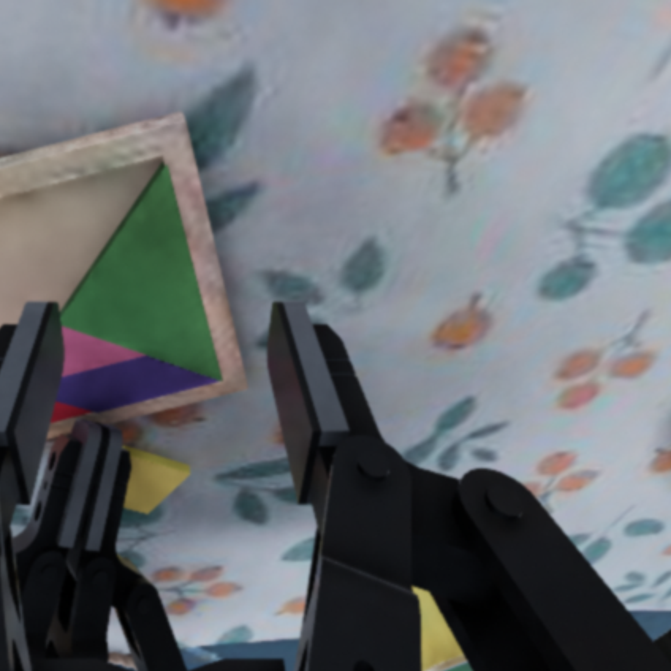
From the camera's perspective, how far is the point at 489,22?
15.0 cm

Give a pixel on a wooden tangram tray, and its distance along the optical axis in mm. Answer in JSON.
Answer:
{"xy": [54, 206], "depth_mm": 137}

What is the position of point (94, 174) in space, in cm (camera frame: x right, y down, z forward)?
(-6.9, -4.6, 13.4)

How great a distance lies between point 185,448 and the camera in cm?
24.8

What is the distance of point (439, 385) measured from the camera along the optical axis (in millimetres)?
271

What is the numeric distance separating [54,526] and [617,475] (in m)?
0.312

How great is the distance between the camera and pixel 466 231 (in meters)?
0.207

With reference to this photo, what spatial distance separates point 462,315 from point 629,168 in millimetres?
76

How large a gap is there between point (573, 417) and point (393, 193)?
183mm

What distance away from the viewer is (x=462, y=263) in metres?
0.219

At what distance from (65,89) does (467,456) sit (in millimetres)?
268

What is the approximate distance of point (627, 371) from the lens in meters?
0.308

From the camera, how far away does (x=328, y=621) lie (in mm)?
78

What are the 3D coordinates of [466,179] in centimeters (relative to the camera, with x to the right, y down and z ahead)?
(4.0, -5.6, 18.9)

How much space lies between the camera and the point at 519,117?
0.178 meters
